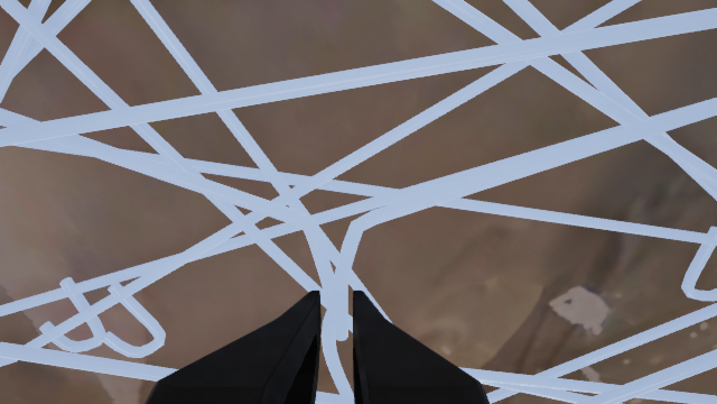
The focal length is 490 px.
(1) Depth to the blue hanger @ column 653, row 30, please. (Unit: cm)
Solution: The depth is 11.4 centimetres.
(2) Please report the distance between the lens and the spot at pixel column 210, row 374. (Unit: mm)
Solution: The spot at pixel column 210, row 374 sits about 85 millimetres away.
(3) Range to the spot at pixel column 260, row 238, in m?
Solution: Maybe 0.174 metres.
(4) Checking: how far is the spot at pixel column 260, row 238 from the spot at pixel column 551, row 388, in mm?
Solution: They're about 148 millimetres apart.
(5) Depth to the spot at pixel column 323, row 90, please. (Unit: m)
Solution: 0.121 metres, roughly.
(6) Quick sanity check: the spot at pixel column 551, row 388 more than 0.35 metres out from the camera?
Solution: no
